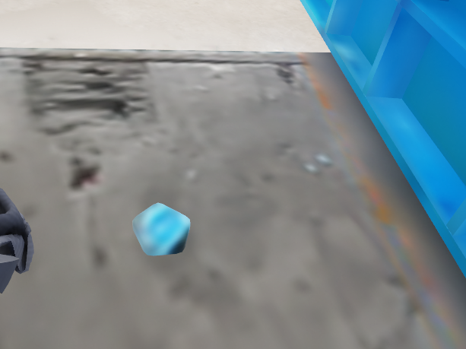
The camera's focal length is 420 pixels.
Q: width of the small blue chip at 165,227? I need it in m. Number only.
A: 0.016
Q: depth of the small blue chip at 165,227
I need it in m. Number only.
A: 0.123
